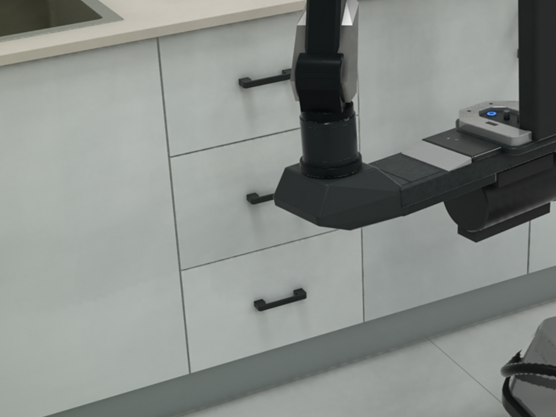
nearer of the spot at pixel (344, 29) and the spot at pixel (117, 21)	the spot at pixel (344, 29)
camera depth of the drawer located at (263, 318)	7.7 feet
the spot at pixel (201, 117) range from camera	7.0 feet
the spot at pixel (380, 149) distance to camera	7.6 feet
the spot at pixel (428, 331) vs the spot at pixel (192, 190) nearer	the spot at pixel (192, 190)
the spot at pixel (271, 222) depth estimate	7.5 feet
